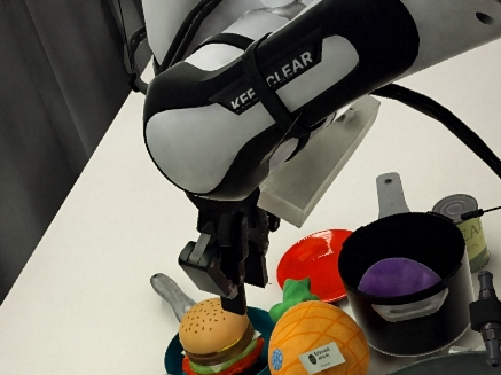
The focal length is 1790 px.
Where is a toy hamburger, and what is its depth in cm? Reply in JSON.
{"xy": [206, 323], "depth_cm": 160.5}
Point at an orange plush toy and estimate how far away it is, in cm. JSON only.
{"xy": [302, 359], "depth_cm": 153.0}
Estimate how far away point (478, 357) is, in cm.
152.5
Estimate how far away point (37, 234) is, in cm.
285.0
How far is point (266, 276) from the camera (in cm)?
148.7
